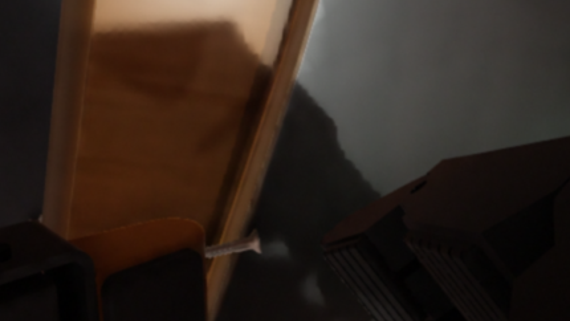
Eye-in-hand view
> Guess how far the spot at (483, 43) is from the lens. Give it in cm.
15.1
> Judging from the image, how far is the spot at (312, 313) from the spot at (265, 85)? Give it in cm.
6.7
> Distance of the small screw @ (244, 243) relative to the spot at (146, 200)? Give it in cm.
2.8
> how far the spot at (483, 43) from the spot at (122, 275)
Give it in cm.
11.0
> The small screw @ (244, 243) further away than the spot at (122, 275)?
yes
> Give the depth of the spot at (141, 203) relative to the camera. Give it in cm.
14.5
